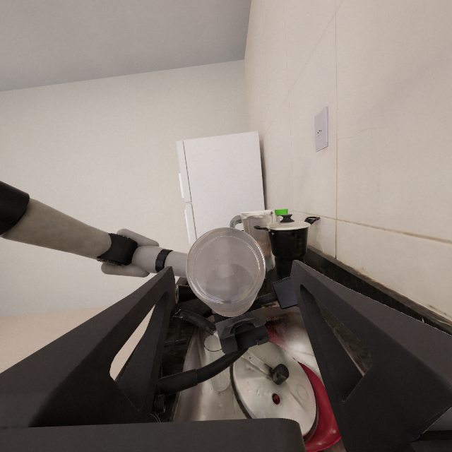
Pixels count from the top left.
hand lateral shift for the point at x=269, y=388 (mm; positive means right): 89
hand lateral shift for the point at x=232, y=343 (mm; count right as positive): 5
hand lateral shift for the point at x=188, y=411 (mm; use signs: + is right): -75
the point at x=232, y=343 camera range (mm): 238
the point at x=188, y=411 depth (from camera) (mm): 337
the point at x=269, y=388 z-depth (mm): 377
